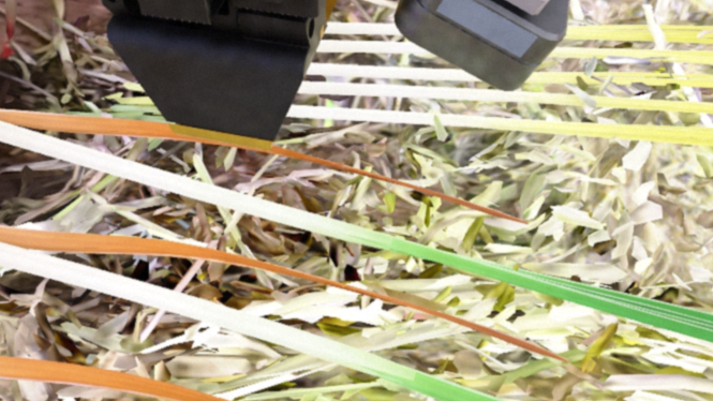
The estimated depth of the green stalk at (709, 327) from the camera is 0.33 meters.
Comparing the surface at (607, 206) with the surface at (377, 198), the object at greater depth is the surface at (377, 198).
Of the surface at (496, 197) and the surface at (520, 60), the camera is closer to the surface at (520, 60).
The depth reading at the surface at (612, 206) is 0.52 meters.
